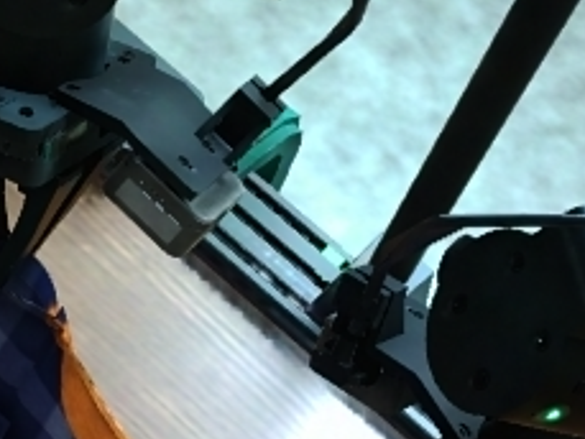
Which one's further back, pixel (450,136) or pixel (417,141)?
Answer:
pixel (417,141)
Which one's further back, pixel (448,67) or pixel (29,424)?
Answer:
pixel (448,67)
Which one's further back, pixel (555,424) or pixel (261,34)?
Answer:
pixel (261,34)
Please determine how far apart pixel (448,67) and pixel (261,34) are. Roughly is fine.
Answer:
approximately 28 cm
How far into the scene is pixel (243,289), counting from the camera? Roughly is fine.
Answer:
approximately 79 cm
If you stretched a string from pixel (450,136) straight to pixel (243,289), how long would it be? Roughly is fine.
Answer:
approximately 18 cm
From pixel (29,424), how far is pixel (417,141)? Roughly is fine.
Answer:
approximately 134 cm
